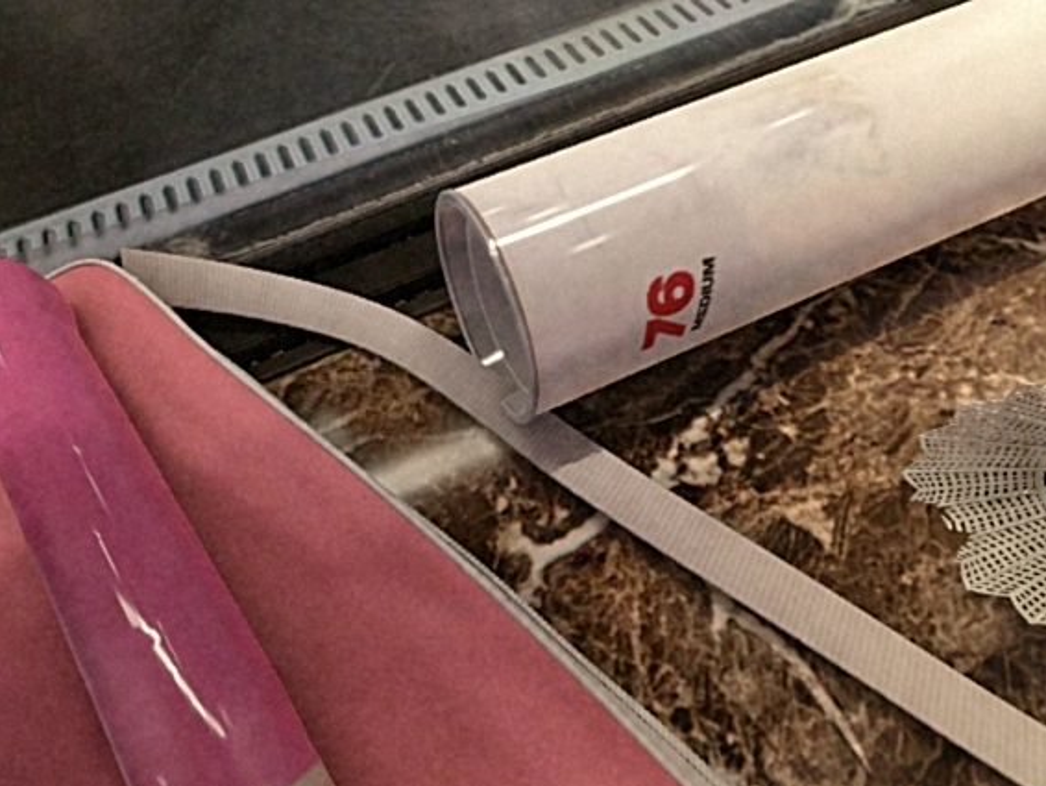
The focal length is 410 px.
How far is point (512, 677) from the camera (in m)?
0.092
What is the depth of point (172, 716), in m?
0.068
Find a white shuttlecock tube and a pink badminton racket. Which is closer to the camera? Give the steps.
White shuttlecock tube: pixel (817, 150), depth ≈ 9.5 cm
Pink badminton racket: pixel (169, 635), depth ≈ 7.4 cm
Comparison: 7.4 < 9.5
Answer: pink badminton racket
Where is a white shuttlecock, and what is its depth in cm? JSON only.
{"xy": [1032, 555], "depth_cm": 11.8}
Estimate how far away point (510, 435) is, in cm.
13.6
